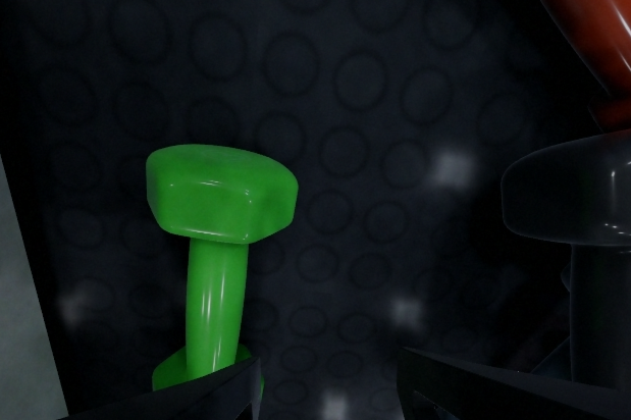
**Question:** For alignment with the green dumbbell located at <245, 202>, is a left correction of the hand required? Return JSON.
**Answer:** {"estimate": true}

**Question:** how far is the green dumbbell located at <245, 202> off the gripper line vertically in the hand cam
Measure in inches. Return JSON. Positive means down.
**Answer:** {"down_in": -2.0}

**Question:** how far to pixel <82, 48> from gripper tips in each direction
Measure in inches. Return JSON. Count right and down and forward as positive.
**Answer:** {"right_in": -4.3, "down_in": -4.7, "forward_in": 2.5}

